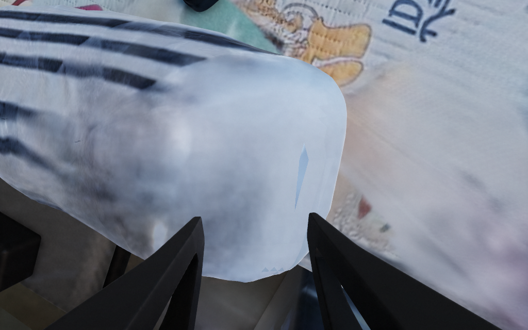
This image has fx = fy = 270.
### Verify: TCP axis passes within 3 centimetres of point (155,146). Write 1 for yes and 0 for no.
0

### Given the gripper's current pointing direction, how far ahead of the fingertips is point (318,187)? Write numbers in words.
five centimetres

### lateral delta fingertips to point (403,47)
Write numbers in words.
right by fourteen centimetres

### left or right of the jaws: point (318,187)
right

